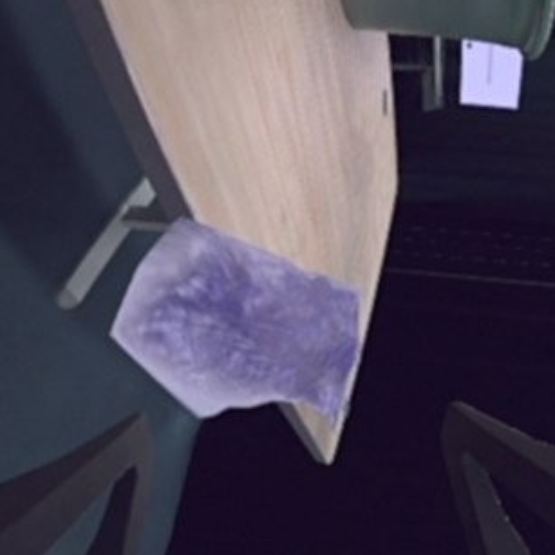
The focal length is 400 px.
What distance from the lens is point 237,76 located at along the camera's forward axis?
0.600 feet

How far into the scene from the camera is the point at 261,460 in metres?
1.275

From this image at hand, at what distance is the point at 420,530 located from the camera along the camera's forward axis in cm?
99.8

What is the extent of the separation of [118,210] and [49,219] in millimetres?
194

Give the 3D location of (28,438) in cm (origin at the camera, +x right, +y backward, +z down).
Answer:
(-54.8, -72.6, 35.8)

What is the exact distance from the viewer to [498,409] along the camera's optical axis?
3.939ft

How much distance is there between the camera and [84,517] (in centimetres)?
87.4

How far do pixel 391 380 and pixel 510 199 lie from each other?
3.413 ft

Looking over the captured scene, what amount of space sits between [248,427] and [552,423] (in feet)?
3.498

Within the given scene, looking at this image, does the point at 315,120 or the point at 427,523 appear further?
the point at 427,523

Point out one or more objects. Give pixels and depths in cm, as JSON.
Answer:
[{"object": "thin purple sheet", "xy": [263, 335], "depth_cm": 21.7}]

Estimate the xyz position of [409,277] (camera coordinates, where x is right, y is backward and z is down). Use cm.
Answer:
(54.4, -160.8, 0.4)

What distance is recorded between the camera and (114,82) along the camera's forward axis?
0.404 ft

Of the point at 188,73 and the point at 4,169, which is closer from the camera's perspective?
the point at 188,73

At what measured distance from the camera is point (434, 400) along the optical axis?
1.295m

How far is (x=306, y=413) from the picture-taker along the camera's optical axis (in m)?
0.370

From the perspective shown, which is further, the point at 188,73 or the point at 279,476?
the point at 279,476

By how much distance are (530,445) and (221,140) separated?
0.555ft
